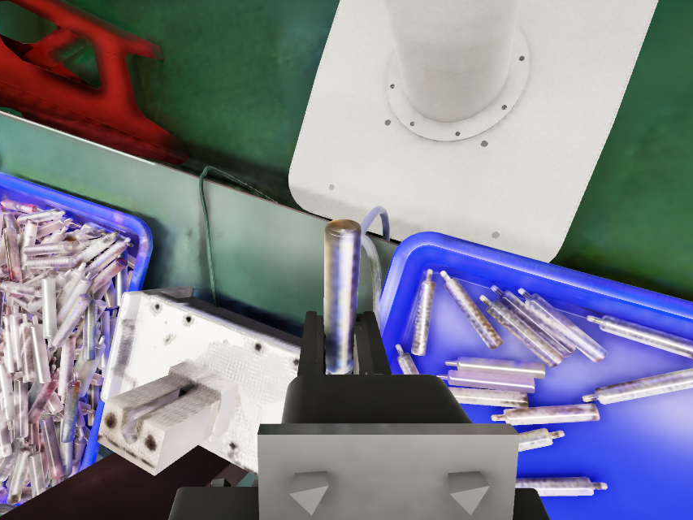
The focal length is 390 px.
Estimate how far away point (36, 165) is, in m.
0.450
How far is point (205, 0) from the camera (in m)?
1.294
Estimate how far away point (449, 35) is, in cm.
45.3
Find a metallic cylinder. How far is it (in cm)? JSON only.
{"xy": [338, 243], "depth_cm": 10.7}
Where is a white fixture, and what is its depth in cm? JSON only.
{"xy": [205, 399], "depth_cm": 26.0}
